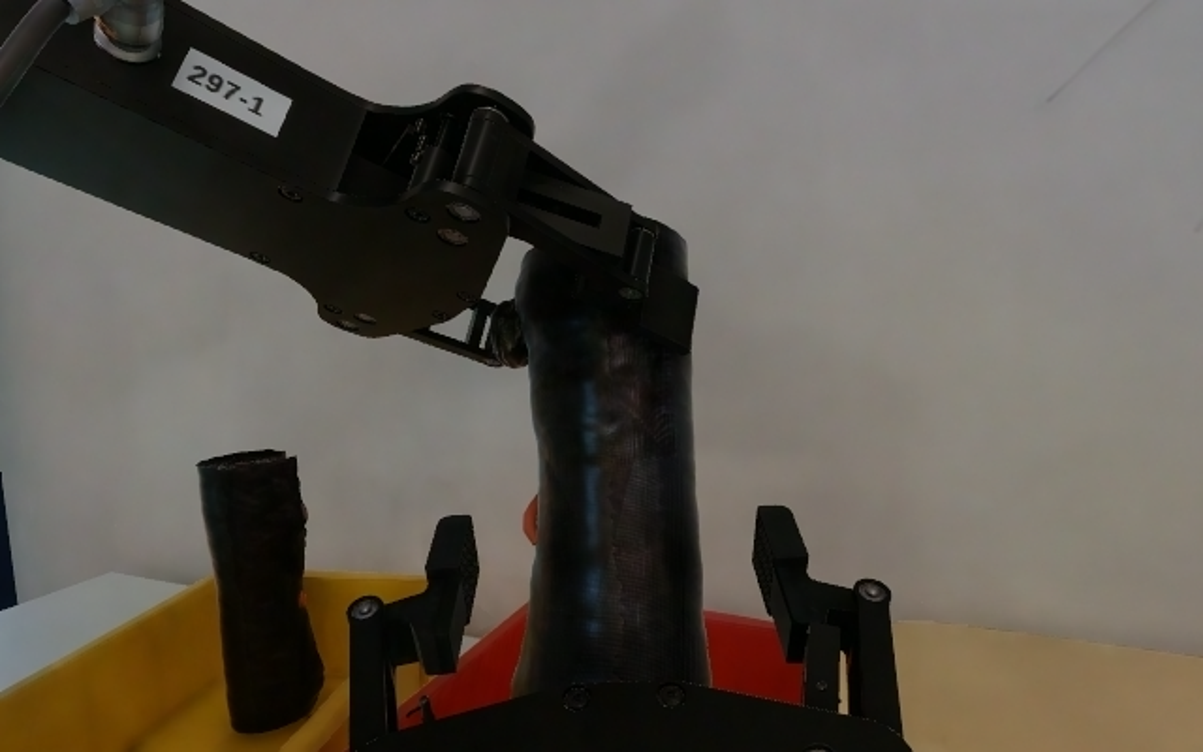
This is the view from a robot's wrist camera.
**What is the true length of the black roll at (254, 645), not its size in pixels?**
close to 167 millimetres

**At what distance from the camera does the black roll at (254, 645) appear?**
401 millimetres.

